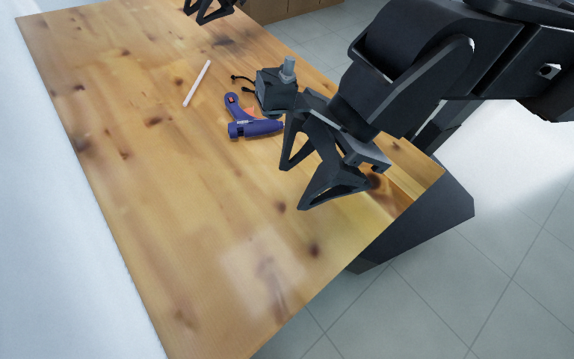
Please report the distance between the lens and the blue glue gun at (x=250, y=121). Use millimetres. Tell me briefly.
Depth: 409mm.

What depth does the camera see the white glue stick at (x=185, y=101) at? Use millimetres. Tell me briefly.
It's 446mm away.

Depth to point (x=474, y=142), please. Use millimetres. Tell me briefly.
1515mm from the camera.

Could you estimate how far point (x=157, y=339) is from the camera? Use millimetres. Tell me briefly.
258mm or so.

